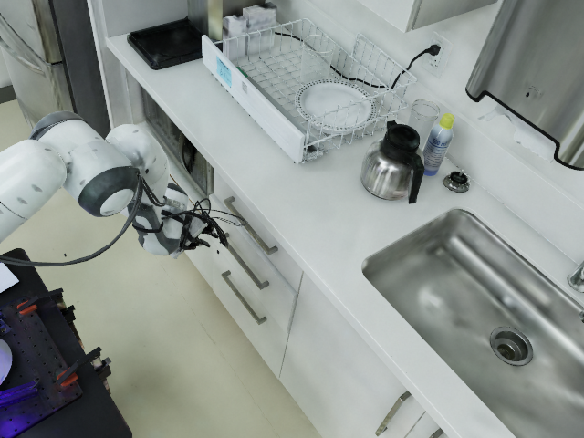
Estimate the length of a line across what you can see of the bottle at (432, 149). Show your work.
True span ≈ 6.3 cm
Edge pixels: (424, 146), (445, 154)
Apparent span = √((445 − 424)² + (154 − 146)²) = 22 px
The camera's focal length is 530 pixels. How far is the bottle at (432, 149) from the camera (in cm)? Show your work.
Depth = focal length × true span ÷ apparent span = 530 × 6.3 ÷ 22 = 151.8 cm
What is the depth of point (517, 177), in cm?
145.7
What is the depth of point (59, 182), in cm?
87.1
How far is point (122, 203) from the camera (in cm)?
93.2
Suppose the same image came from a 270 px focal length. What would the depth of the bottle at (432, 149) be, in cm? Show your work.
Depth = focal length × true span ÷ apparent span = 270 × 6.3 ÷ 22 = 77.3 cm
